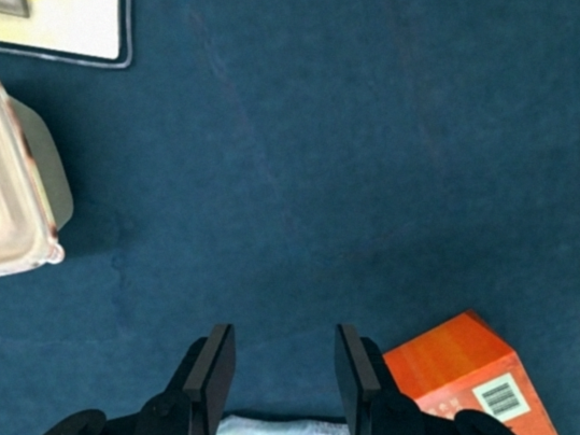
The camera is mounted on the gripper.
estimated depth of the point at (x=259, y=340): 25 cm
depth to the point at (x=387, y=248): 23 cm
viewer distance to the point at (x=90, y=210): 23 cm
